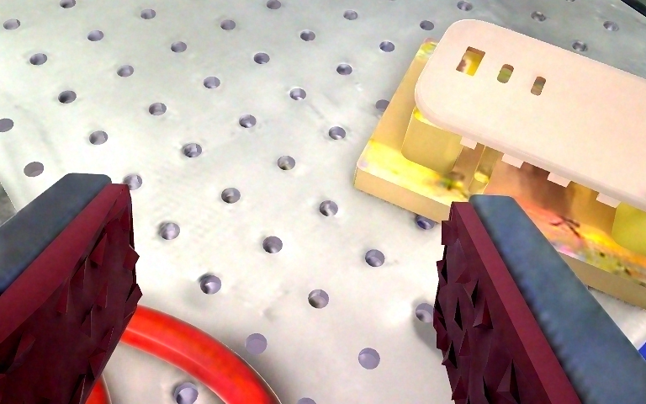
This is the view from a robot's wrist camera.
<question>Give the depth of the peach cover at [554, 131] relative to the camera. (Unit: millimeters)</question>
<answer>about 182 millimeters</answer>
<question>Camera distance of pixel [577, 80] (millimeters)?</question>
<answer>about 194 millimeters</answer>
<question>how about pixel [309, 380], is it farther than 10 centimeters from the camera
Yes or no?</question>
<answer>yes</answer>
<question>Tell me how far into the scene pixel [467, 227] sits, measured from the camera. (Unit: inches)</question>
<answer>about 2.5 inches</answer>
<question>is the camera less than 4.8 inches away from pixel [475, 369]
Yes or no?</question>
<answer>yes</answer>
